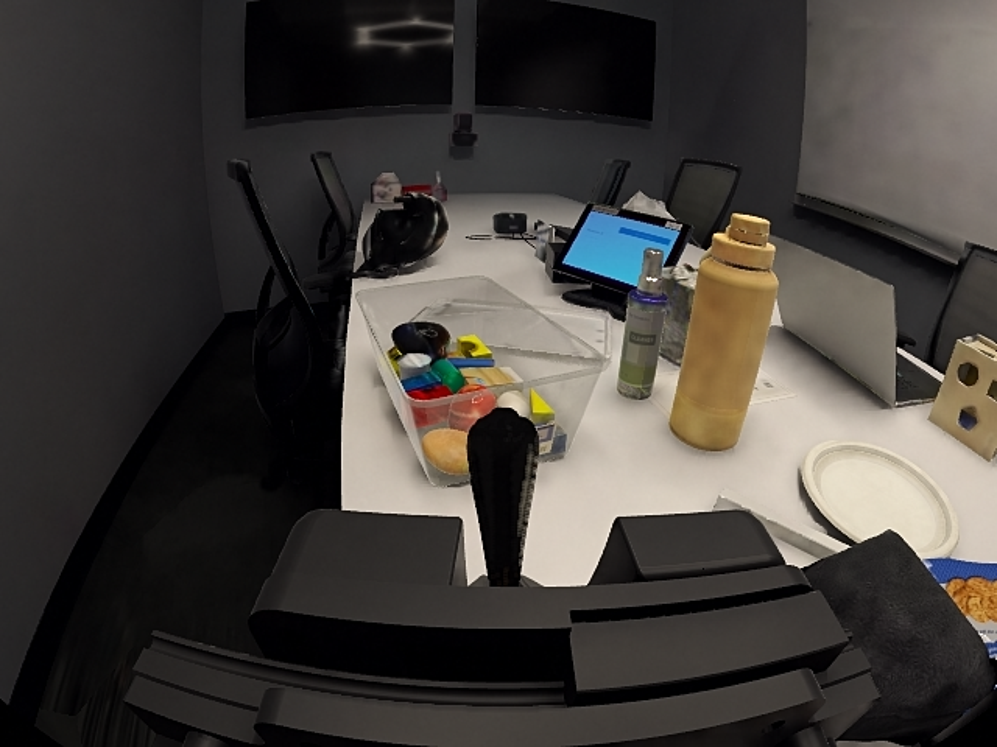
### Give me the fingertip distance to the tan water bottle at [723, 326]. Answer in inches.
15.3 in.

